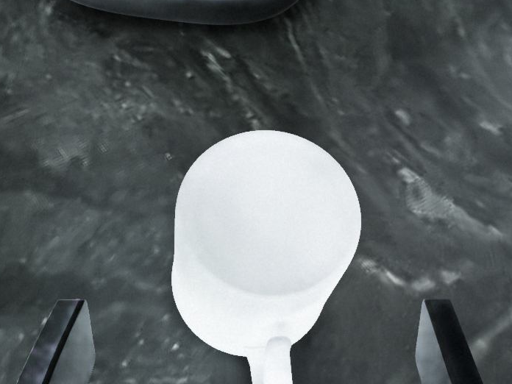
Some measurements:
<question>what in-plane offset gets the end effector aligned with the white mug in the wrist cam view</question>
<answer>Shift 0.008m left and 0.002m up.</answer>
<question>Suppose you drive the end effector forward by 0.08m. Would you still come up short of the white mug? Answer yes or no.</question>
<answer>No</answer>
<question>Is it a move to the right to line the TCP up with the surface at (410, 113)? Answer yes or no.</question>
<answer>Yes</answer>
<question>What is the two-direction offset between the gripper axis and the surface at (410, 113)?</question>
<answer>Go 0.080m right and 0.014m down.</answer>
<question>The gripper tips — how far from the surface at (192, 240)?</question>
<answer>About 0.037m straight-line.</answer>
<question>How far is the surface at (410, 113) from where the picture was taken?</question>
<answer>Looks like 0.330m.</answer>
